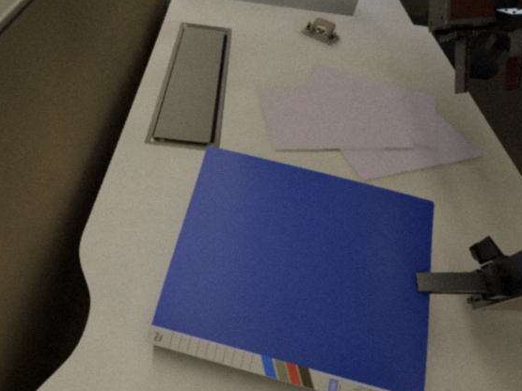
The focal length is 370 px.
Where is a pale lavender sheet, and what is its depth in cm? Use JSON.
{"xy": [361, 112], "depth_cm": 81.1}
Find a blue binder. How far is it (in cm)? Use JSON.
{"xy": [283, 294], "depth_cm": 43.8}
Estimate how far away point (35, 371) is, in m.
0.510
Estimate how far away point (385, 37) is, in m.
1.081
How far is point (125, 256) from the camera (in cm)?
53.1
